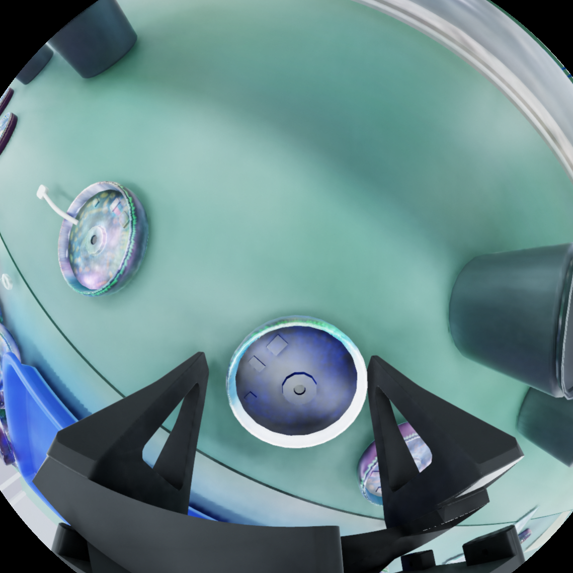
Where's the point at (456,291) relative to the claw, left or right? Reply in plain English. Answer: Hmm, right.
Which way and how far, horizontally and vertically, to line the fingers up with the point at (42,318)? Reply in plain English. Answer: Translate 180 mm left and 14 mm up.
How far is the point at (456,291) from where the picture was taken? Reply in plain English. Answer: It's 111 mm away.
Quick one: lateral offset from the jaws to the point at (93,289)? Reply in plain English. Answer: It comes to 107 mm left.
How far does the hand have to reach forward to get level with the point at (93,289)? Reply in plain English. Answer: Close to 13 mm.
up/down in my cam frame to face the point at (93,289)
Reply in plain English. Answer: Head up to aim at the point at (93,289).
